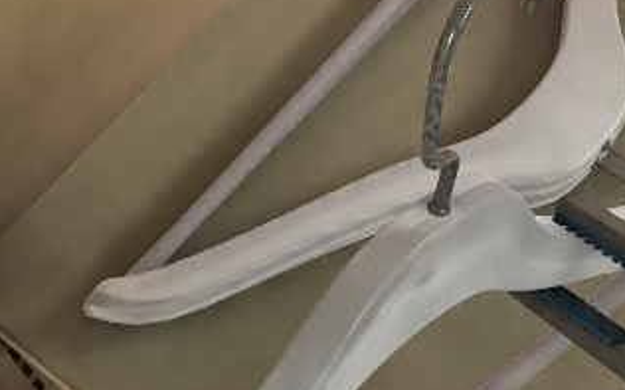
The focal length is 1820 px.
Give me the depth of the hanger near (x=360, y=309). 53 cm
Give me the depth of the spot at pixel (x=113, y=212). 97 cm
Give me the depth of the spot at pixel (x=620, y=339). 64 cm
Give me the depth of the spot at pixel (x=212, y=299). 91 cm
